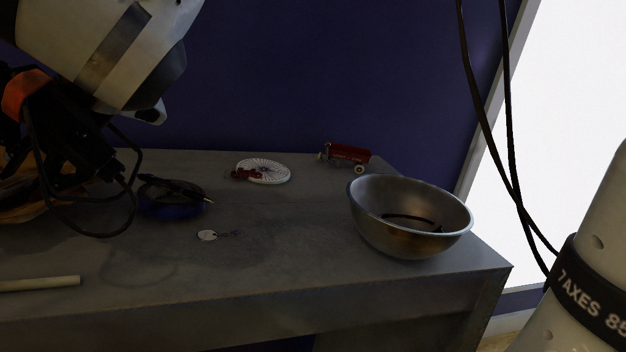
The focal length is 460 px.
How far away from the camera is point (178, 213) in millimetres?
655

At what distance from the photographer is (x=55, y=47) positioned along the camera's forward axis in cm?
37.7

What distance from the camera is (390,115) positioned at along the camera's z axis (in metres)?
1.098

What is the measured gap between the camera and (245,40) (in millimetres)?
876

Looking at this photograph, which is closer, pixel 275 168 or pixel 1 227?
pixel 1 227

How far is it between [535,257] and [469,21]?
2.487ft

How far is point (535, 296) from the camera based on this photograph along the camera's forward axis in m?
1.782

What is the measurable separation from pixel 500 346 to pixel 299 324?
4.547 ft

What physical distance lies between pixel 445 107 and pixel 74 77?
0.935 meters

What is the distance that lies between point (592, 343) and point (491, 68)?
3.219 ft

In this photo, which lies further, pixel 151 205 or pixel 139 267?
pixel 151 205

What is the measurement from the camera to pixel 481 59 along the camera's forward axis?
1133 millimetres

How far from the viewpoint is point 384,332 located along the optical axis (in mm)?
980

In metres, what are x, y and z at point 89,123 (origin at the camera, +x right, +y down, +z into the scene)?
(-0.238, -0.056, 0.486)

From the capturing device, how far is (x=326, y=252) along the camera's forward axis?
2.187 feet

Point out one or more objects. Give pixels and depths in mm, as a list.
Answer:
- black sunglasses [430, 222]: 747 mm
- white key tag [208, 233]: 648 mm
- red bicycle shaped keychain [246, 172]: 834 mm
- dark pen [184, 192]: 674 mm
- blue tape roll [171, 209]: 649 mm
- wooden spoon [13, 286]: 477 mm

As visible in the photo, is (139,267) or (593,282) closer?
(593,282)

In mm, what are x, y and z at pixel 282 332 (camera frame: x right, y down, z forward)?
(-40, 207, 601)
